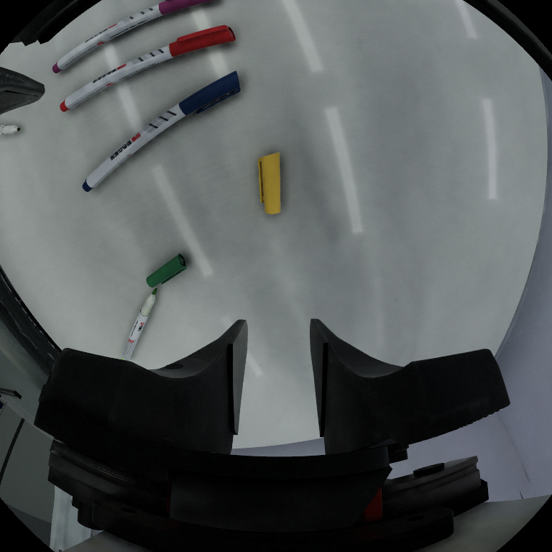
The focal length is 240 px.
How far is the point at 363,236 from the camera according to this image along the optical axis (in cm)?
18.6

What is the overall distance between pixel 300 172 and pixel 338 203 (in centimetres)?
3.7

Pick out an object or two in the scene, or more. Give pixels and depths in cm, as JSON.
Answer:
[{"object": "blue pen cap", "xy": [228, 85], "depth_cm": 11.4}, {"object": "green pen cap", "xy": [177, 268], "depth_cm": 18.1}, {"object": "red pen cap", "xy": [212, 37], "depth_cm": 9.5}, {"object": "yellow pen cap", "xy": [264, 167], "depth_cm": 14.6}]

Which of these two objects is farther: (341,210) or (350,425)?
(341,210)

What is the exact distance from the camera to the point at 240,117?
13.6cm

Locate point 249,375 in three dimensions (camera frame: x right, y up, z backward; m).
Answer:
(-0.033, -0.120, -0.277)

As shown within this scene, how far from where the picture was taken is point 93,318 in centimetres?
22.3

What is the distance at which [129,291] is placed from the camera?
0.205 metres

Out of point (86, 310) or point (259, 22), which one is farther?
point (86, 310)

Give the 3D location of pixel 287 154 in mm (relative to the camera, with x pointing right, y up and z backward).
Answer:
(8, 82, -151)

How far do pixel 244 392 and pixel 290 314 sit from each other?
0.493 ft

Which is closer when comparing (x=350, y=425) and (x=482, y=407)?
(x=482, y=407)

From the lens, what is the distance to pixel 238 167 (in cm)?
15.4

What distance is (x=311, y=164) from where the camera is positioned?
155mm

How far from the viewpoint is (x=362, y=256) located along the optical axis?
0.196 m

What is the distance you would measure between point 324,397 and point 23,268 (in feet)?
1.134

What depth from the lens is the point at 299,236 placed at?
18.4cm

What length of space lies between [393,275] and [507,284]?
208mm
